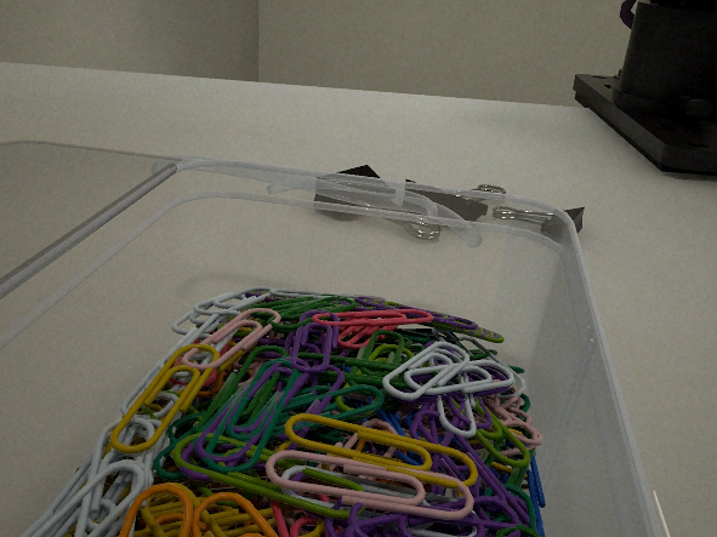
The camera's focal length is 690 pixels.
1. Which is nearest the camera out of pixel x=317, y=388 and pixel x=238, y=307?
pixel x=317, y=388
2. Which is nearest the camera out of pixel x=261, y=452 and pixel x=624, y=175?
pixel x=261, y=452
3. Which is nearest the camera out of pixel x=530, y=115 and pixel x=362, y=358?
pixel x=362, y=358
4. Tell me how far into the scene pixel x=400, y=114 sits, measured from the camera. In cm, please.
41.6 centimetres
5. Distance, pixel x=261, y=452 to pixel x=400, y=114 (cm)?
33.8 centimetres
6. Say how far pixel x=624, y=175 is from pixel x=362, y=358. In cm, please.
24.8 centimetres
